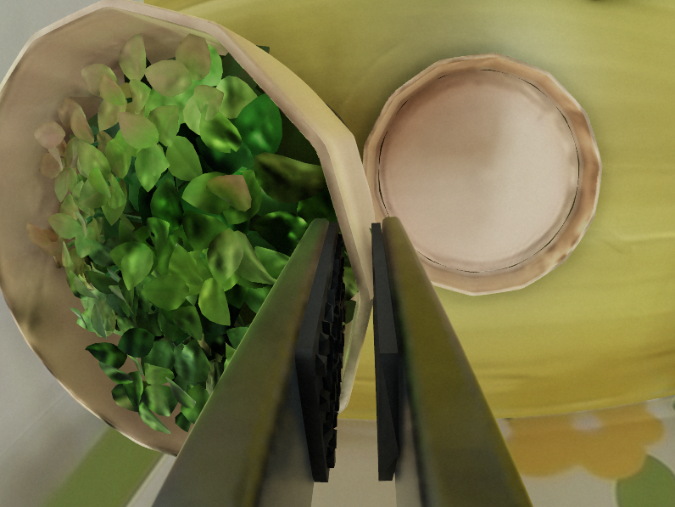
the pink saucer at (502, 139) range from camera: 20.4 centimetres
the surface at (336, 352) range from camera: 6.7 centimetres
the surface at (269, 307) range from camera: 5.0 centimetres
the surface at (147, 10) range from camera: 6.3 centimetres
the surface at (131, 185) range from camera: 10.9 centimetres
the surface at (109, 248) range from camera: 11.3 centimetres
